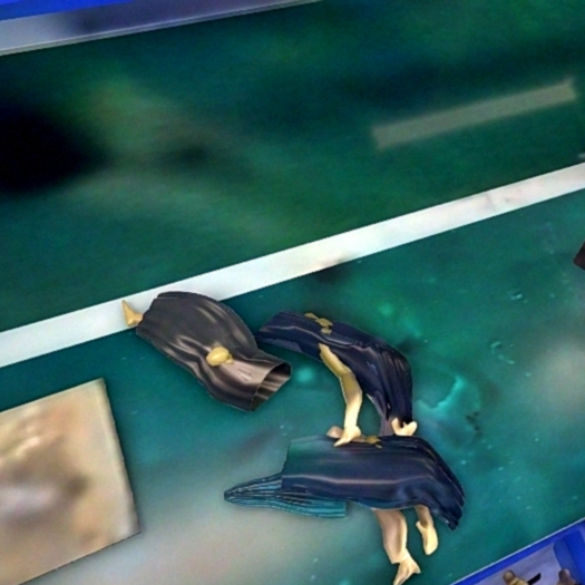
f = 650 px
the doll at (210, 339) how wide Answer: ~3 in
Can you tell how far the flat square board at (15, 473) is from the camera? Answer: ~26 in
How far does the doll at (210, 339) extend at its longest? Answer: ~7 in
